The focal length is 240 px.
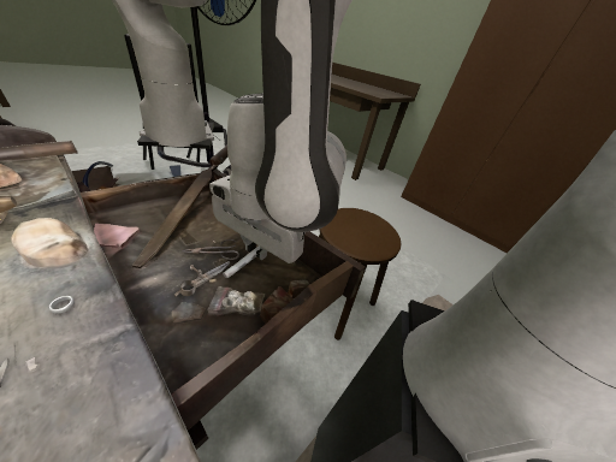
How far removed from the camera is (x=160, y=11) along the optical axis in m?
0.525

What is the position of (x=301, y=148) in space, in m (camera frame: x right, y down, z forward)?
(-0.006, -0.081, 0.232)

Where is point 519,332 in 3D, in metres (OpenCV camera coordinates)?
(0.146, 0.070, 0.163)

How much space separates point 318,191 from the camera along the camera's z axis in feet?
0.817

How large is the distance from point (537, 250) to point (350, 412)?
0.420m

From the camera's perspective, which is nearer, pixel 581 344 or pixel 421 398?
pixel 581 344

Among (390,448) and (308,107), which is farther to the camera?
(390,448)

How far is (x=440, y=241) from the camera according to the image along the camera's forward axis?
5.741 ft

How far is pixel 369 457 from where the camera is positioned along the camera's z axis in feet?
0.992

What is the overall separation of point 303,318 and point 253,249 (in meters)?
0.180

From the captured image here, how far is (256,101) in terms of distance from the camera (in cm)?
29.4

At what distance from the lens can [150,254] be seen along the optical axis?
17.98 inches

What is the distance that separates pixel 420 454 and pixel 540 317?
158 millimetres

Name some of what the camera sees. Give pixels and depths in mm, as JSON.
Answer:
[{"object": "off-white cylindrical stick", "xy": [235, 267], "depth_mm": 453}, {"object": "long flat brown bar", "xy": [201, 183], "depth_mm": 612}, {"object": "beige rounded block", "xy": [48, 248], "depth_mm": 297}, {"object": "flat grey-brown polygon", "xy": [185, 313], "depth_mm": 386}]

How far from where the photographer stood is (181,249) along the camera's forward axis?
0.499 metres

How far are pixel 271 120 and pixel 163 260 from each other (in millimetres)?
382

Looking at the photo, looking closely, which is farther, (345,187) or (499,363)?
(345,187)

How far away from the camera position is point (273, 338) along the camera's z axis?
355 mm
